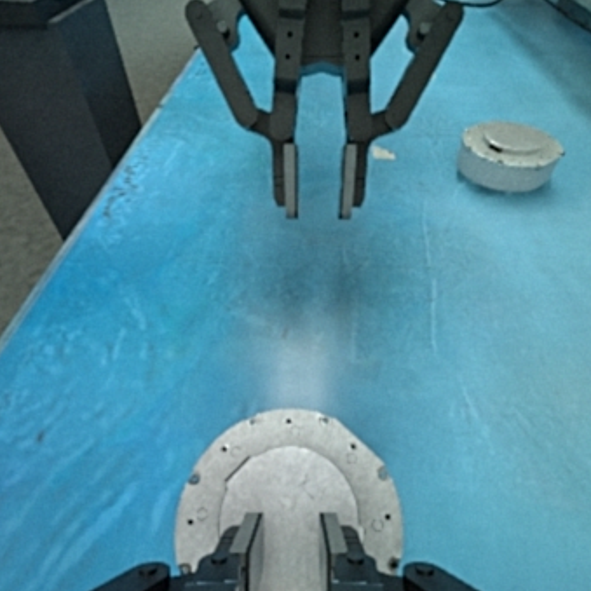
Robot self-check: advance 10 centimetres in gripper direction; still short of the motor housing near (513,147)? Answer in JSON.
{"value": true}
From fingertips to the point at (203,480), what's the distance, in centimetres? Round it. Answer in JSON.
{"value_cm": 5}
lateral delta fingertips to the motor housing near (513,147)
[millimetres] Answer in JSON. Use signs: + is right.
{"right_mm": 208}
